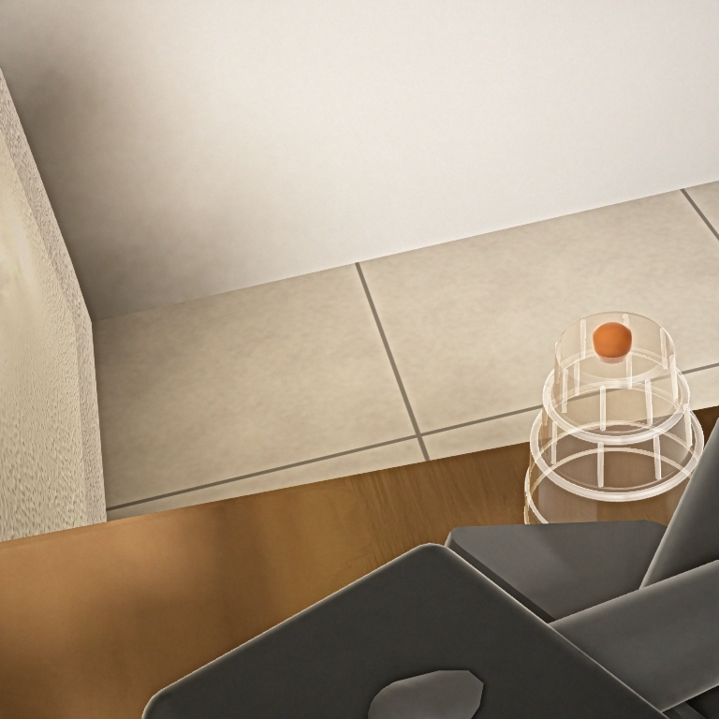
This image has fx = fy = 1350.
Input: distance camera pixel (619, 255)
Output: Around 1.71 metres.
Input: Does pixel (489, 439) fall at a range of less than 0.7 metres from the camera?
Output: No.
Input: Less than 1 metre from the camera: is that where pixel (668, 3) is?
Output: No.
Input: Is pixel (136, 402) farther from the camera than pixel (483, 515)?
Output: Yes.
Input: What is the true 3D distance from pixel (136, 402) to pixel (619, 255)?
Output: Around 0.63 metres.
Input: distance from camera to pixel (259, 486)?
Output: Around 1.48 metres.
